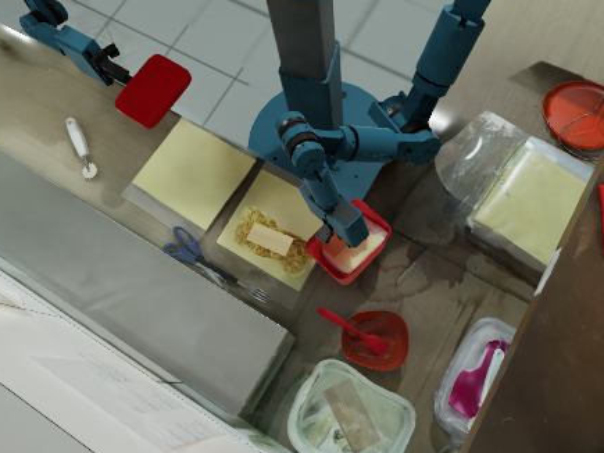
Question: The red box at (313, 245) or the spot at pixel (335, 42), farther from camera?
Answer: the spot at pixel (335, 42)

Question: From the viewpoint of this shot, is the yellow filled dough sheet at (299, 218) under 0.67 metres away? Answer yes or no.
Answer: no

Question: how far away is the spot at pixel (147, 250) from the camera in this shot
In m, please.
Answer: 1.104 metres

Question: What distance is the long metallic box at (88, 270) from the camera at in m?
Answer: 1.105 metres

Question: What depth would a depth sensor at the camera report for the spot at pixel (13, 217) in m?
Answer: 1.156 metres

